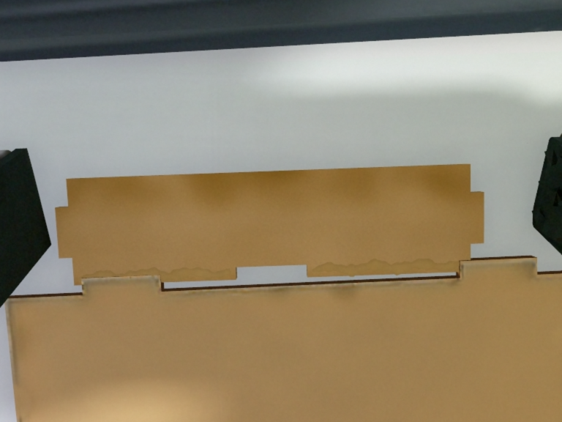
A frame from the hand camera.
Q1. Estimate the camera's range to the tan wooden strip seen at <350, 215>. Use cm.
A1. about 9.8 centimetres

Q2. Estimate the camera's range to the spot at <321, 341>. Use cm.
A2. about 10.0 centimetres

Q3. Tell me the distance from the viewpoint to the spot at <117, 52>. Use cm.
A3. about 9.6 centimetres

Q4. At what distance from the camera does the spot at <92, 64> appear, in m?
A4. about 0.098 metres

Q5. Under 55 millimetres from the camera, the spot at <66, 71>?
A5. no

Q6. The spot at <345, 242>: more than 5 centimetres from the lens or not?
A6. yes

